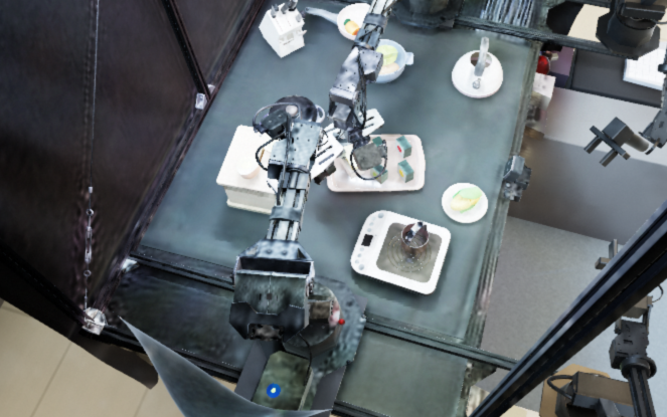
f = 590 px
Checking: how far is the white kettle near [477, 71] from my camera right now? I need it in m. Roughly is fine.

Roughly 1.4 m from the viewpoint.

Give the depth of the toy vegetable near [460, 203] relative to the camera. I need it in m. Roughly is fine.

That's 1.3 m.

Depth to pixel [161, 281], please. I need it in m. Roughly is fine.

Somewhere near 1.3 m.

is pixel [550, 54] nearer to camera compared to the white toy appliance near [379, 246]

no

Between the toy vegetable near [460, 203] and the white kettle near [477, 71], how far is it? I need it in m. Roughly is fine.

approx 0.3 m

